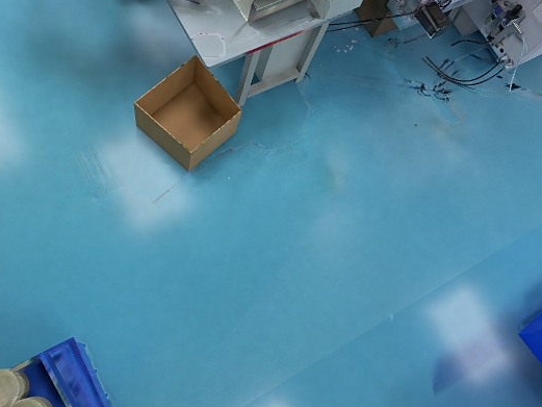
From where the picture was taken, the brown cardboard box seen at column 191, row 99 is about 8 feet away.
